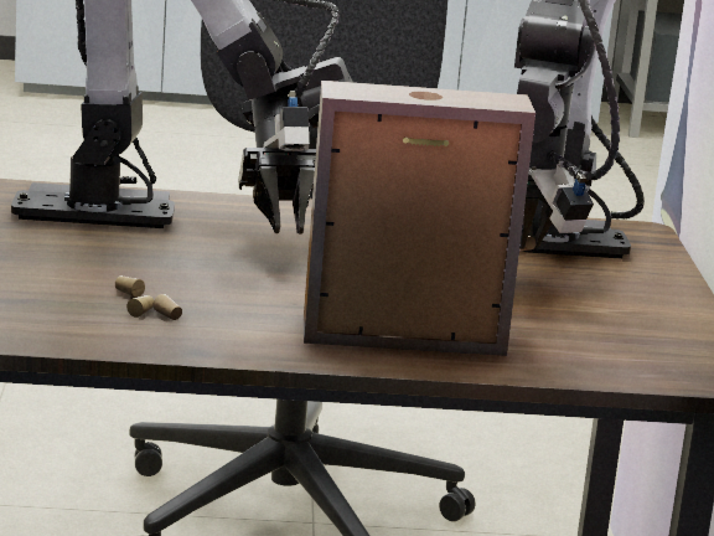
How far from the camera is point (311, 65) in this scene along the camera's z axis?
6.992 feet

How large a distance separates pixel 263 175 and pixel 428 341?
1.029 ft

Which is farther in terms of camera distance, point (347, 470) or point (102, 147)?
point (347, 470)

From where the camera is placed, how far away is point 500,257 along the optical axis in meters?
1.962

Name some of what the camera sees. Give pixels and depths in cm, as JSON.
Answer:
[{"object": "brown wooden box", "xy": [376, 261], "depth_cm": 195.9}, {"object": "tan cork", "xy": [171, 309], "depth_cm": 200.7}]

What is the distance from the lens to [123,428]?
3480mm

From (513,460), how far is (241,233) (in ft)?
4.339

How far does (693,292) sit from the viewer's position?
224.3 centimetres

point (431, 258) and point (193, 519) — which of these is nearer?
point (431, 258)

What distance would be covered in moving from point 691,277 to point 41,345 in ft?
2.741

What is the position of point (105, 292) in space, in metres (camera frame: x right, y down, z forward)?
(-0.283, 0.027, 2.080)

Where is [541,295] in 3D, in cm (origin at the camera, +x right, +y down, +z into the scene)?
(21.8, 3.3, 218.6)

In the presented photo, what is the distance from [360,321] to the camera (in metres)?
1.982

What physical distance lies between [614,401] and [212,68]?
1426 mm

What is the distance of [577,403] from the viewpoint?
6.335 ft

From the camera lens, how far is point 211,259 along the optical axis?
221.0 cm

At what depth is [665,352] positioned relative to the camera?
6.709 ft

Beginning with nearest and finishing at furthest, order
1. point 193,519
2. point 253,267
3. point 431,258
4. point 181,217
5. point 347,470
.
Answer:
point 431,258, point 253,267, point 181,217, point 193,519, point 347,470
